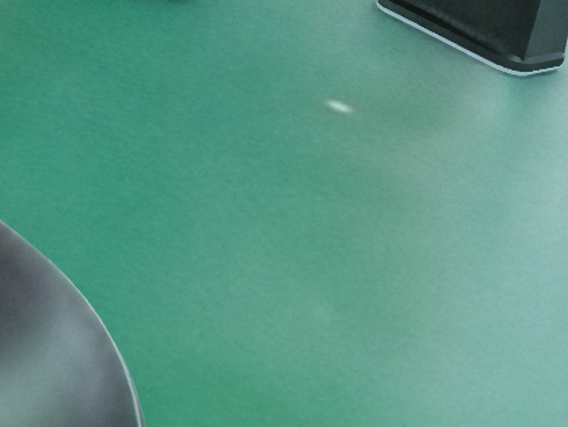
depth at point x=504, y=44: 44.2 cm
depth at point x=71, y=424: 13.8 cm
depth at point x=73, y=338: 14.8 cm
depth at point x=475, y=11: 44.9 cm
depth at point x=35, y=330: 14.4 cm
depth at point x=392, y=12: 46.7 cm
